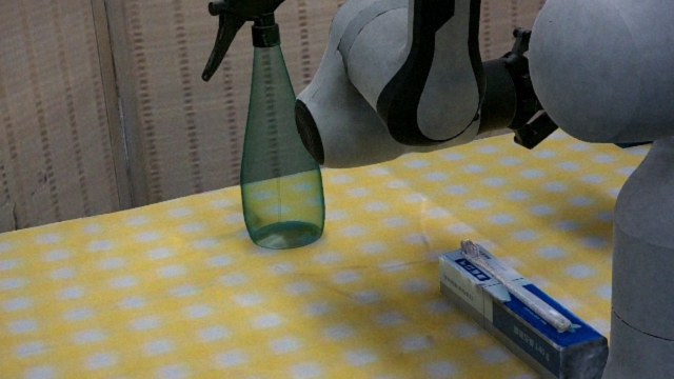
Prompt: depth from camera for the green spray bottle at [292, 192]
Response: About 1.28 metres.

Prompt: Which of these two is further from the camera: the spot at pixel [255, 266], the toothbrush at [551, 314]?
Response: The spot at pixel [255, 266].

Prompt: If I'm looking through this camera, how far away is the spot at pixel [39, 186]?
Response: About 1.59 metres.

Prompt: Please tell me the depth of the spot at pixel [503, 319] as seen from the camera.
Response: About 1.06 metres.

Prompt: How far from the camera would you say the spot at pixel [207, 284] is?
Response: About 1.24 metres.

